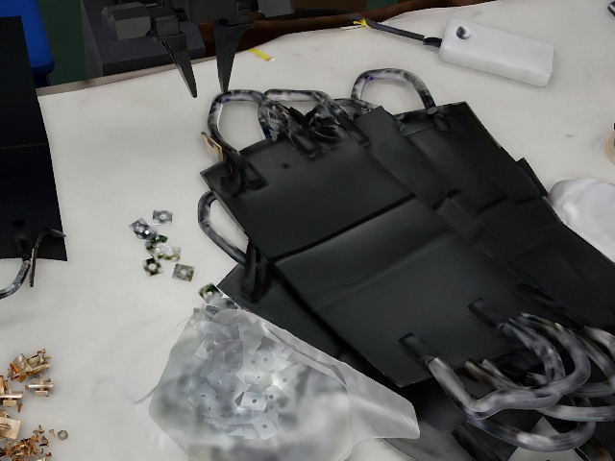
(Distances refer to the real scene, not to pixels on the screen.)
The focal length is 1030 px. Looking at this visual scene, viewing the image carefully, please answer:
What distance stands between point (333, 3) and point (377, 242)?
131.8cm

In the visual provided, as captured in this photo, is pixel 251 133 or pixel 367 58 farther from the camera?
pixel 367 58

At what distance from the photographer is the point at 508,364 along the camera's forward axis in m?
1.072

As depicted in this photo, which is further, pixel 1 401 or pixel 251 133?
pixel 251 133

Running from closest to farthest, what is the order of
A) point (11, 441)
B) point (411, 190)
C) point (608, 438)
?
point (11, 441), point (608, 438), point (411, 190)

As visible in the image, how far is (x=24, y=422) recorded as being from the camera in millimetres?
1060

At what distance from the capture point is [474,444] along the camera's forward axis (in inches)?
41.59

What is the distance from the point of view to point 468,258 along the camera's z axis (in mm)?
1184

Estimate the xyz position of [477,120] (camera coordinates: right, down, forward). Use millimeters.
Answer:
(219, -142, 1324)

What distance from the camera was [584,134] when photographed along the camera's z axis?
1378mm

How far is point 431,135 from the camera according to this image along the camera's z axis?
1.310 metres

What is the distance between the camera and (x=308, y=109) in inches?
52.90

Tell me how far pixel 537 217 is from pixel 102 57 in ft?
1.967

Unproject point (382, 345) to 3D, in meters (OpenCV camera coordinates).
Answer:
(0.080, 0.122, 1.091)

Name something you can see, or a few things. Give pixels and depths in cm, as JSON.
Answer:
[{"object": "gold clasp", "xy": [15, 365], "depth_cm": 107.5}, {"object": "dark grey cable", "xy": [368, 23], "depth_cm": 143.0}, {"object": "white power bank", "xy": [457, 36], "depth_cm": 140.7}]

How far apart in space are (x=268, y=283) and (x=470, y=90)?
0.424 meters

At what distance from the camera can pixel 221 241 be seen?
3.945 ft

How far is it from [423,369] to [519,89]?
0.514m
